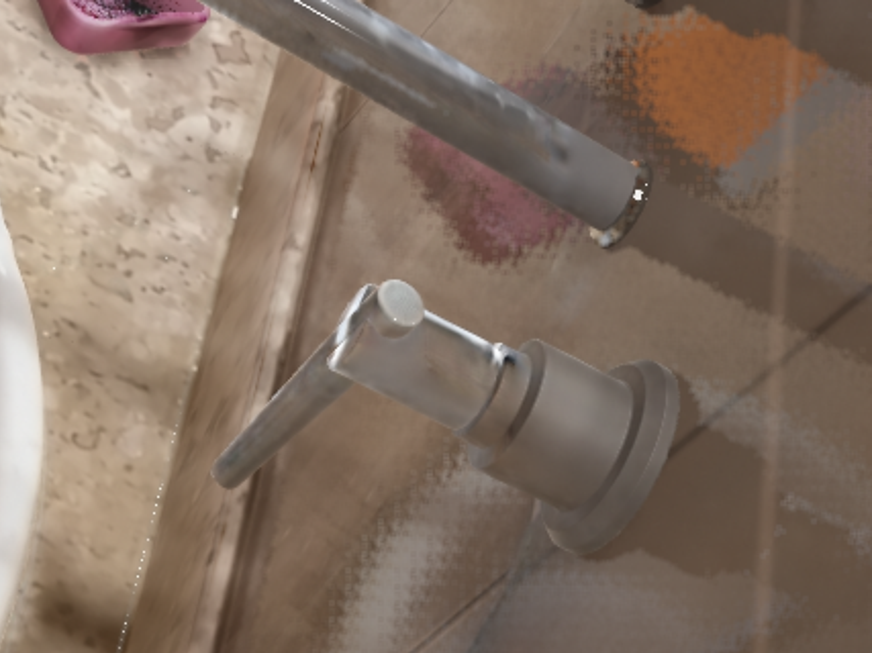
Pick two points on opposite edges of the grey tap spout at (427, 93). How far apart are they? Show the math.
True size ≈ 2.0 cm
Edge pixels: (410, 122), (451, 56)
Size in pixels = √((451 − 410)² + (122 − 56)²) = 78 px
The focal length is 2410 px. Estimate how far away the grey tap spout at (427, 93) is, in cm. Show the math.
Depth = focal length × true size / size in pixels = 2410 × 2.0 / 78 = 61.8 cm
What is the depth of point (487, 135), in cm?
62.5
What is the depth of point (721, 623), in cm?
50.0
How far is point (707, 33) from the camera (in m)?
0.65
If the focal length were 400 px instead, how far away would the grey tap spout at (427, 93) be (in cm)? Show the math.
Depth = focal length × true size / size in pixels = 400 × 2.0 / 78 = 10.3 cm
